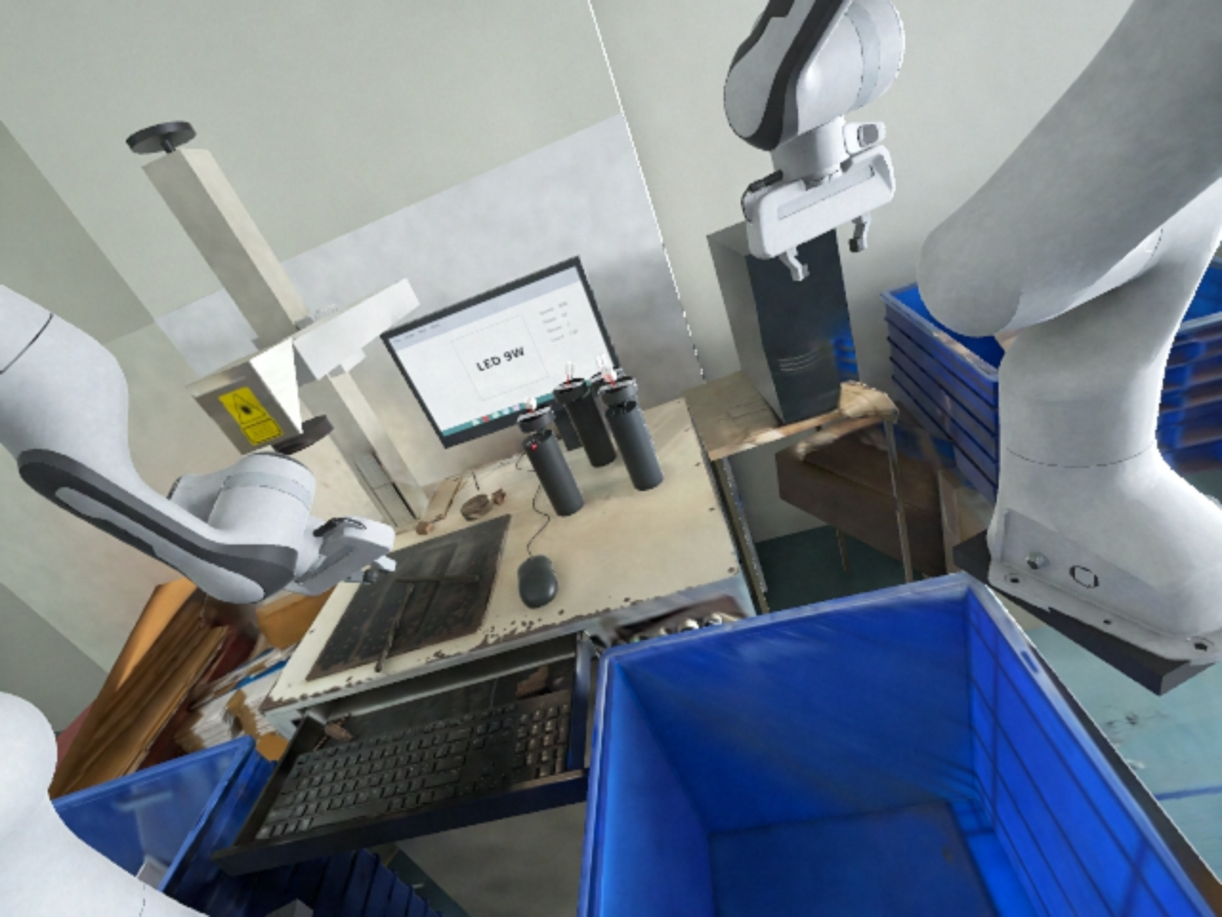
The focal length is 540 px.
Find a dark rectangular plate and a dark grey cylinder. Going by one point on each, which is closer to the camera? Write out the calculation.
Dark rectangular plate: pixel (436, 558), depth ≈ 104.8 cm
Dark grey cylinder: pixel (625, 417), depth ≈ 92.5 cm
Compare the depths: 92.5 < 104.8
Closer: dark grey cylinder
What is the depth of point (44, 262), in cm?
151.1
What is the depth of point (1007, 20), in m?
1.241
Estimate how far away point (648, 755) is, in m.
0.730
